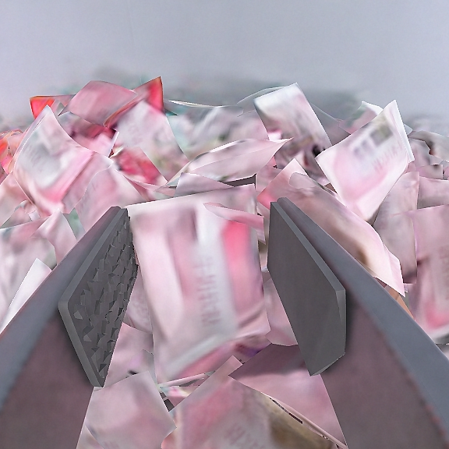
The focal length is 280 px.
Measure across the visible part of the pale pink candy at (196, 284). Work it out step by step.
Real size ≈ 4.1 cm
Opposite edges: (145, 294), (261, 272)
Apparent size = √((261 - 145)² + (294 - 272)²) = 118 px
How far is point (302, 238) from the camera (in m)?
0.06
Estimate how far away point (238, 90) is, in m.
0.20
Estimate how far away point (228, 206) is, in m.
0.10
